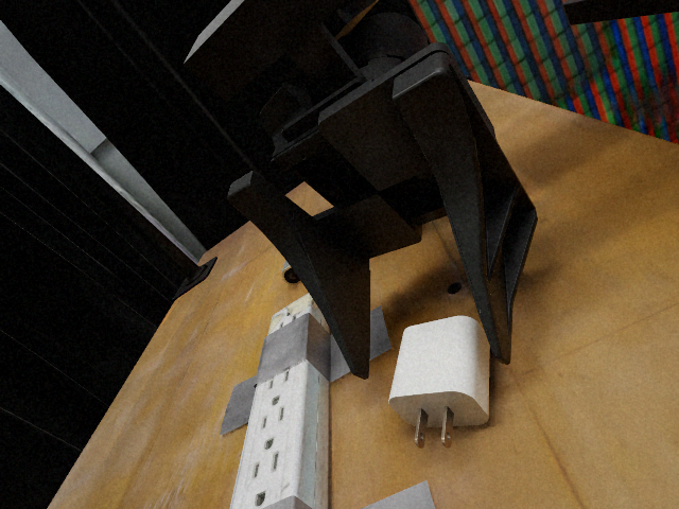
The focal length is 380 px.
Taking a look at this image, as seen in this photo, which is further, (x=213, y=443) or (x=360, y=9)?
(x=213, y=443)

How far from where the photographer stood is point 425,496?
161mm

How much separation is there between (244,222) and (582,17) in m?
0.678

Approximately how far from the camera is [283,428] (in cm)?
20.7

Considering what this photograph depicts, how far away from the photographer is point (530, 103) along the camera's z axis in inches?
15.02

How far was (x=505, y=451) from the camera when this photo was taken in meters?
0.157

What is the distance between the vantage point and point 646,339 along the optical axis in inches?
6.10

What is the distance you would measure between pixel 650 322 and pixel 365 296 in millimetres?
135

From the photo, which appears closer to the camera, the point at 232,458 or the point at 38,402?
the point at 232,458

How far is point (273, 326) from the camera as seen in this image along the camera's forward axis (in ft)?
0.997

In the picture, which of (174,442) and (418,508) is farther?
(174,442)

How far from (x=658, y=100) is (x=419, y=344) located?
3.244 ft

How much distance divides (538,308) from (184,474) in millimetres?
267

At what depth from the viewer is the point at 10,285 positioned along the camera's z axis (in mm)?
526

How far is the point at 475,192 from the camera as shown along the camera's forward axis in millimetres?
149

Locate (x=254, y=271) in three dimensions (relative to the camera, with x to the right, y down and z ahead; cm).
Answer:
(-11.7, 2.4, 52.6)

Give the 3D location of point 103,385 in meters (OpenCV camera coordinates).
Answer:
(-0.356, 0.198, 0.580)
